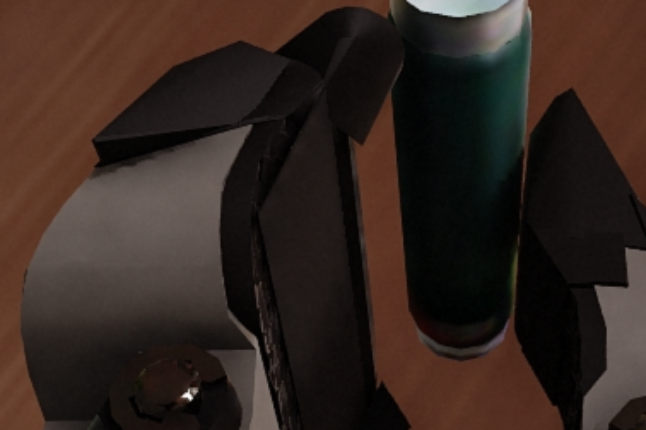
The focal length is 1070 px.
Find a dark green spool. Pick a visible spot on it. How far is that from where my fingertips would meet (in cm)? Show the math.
Where the fingertips would meet: at (459, 146), depth ≈ 13.3 cm
Dark green spool: at (434, 116), depth ≈ 11.4 cm
Forward = object depth − fingertip depth = 11.4 − 13.3 = -1.9 cm
Right of the fingertips ≈ -0.3 cm
Down from the fingertips ≈ -0.2 cm
Total distance = √(forward² + right² + down²) = √((-1.9)² + (-0.3)² + (-0.2)²) = 1.9 cm
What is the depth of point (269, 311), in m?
0.095
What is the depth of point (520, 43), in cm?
11.0
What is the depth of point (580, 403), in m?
0.099
